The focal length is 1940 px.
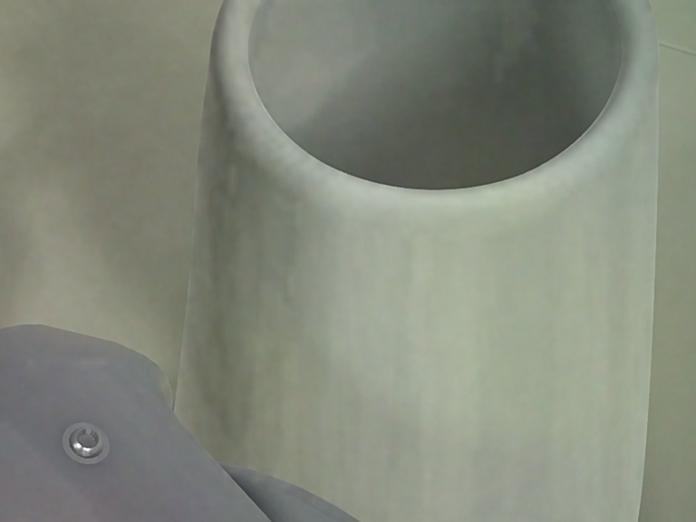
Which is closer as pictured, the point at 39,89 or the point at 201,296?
the point at 201,296

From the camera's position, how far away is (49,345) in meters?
0.168

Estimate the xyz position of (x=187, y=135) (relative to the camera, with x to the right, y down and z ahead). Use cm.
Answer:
(-3.4, -2.6, 40.7)

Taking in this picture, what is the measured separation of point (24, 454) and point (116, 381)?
12 mm

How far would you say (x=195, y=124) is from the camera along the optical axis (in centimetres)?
40.9

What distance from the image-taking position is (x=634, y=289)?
264mm

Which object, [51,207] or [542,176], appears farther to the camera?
[51,207]

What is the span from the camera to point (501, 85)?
0.295 metres

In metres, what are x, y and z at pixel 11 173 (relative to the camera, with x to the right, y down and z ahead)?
(-0.070, -0.018, 0.402)

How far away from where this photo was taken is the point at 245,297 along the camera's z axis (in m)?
0.257

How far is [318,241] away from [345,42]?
0.181 ft

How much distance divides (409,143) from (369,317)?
7.6cm

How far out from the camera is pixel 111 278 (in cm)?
38.8

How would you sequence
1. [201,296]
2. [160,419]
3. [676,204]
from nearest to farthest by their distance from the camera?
[160,419] < [201,296] < [676,204]

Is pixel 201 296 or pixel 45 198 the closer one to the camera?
pixel 201 296

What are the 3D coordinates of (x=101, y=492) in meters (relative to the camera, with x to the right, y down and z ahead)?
(-0.020, 0.019, 0.159)

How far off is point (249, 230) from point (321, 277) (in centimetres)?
1.2

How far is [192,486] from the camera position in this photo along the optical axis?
163 millimetres

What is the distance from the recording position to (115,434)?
0.163 m

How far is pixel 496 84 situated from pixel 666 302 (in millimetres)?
104

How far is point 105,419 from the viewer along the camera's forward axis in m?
0.164

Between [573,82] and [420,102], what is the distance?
3.1cm

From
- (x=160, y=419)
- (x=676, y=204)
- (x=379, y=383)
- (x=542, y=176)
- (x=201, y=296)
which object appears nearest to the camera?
(x=160, y=419)
